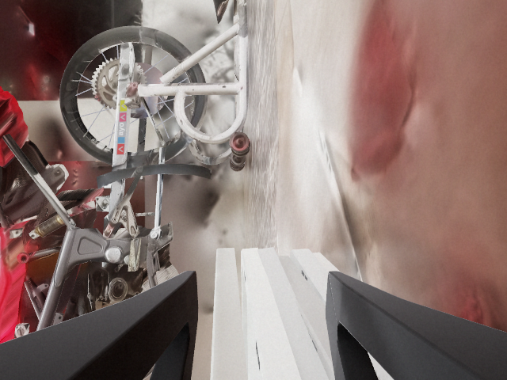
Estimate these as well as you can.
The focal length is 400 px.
Sideways move to line up with the white plastic shelf tray located at column 227, row 307, please. Tell me briefly.
Answer:
1.7 cm left or so.
How far forward of the tool tip is the white plastic shelf tray located at column 227, row 307, along the tool axis? Tell me briefly.
Answer:
Close to 10.7 cm.
Could you tell me how far to the left or right point column 214, row 323 is from the fingers? Tell me briefly.
Answer:
Maybe 2.4 cm left.
How far must the arm move sideways so the gripper is aligned with point column 275, row 289? Tell me briefly.
Answer:
Best guess: 1.2 cm right.
sideways and vertical correction to aim the gripper at point column 247, row 343? Tell me briefly.
Answer:
Jog 0.8 cm left and 20.5 cm down.
At what distance from the camera does point column 275, row 289 appear? Tell me briefly.
Answer:
27.1 cm, roughly.
